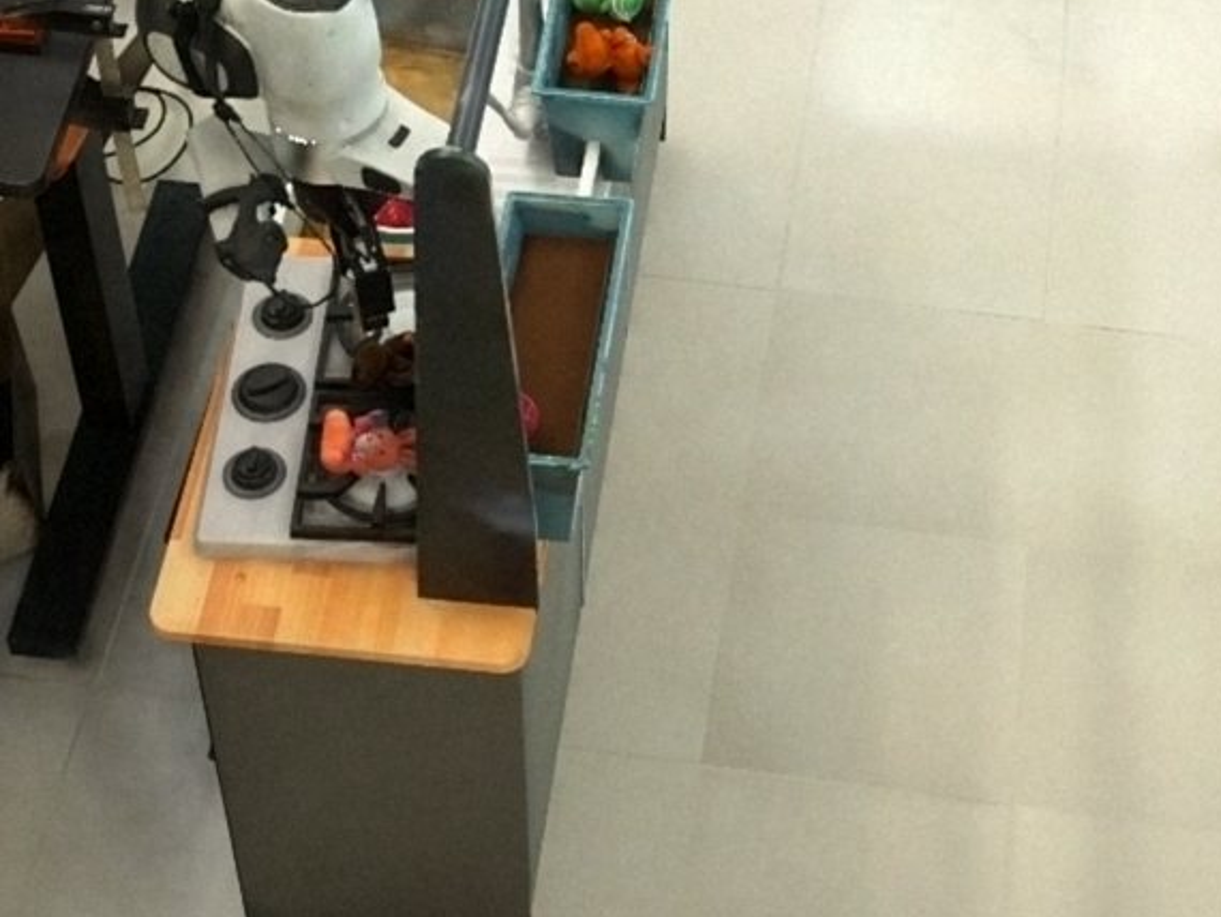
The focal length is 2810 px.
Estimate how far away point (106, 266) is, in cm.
275.2
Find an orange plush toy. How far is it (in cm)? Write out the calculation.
Location: (588, 61)
Edge pixels: (576, 42), (644, 68)
Span in pixels = sqrt((644 - 576)^2 + (68 - 42)^2) = 73 px
Physical span: about 6.1 cm
Depth = focal length * physical span / span in pixels = 2810 * 6.1 / 73 = 234.8 cm
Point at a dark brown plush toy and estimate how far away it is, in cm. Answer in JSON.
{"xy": [380, 361], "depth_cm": 223.5}
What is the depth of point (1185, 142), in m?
3.326
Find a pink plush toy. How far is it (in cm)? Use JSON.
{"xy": [339, 457], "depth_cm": 218.5}
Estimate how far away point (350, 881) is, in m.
2.507
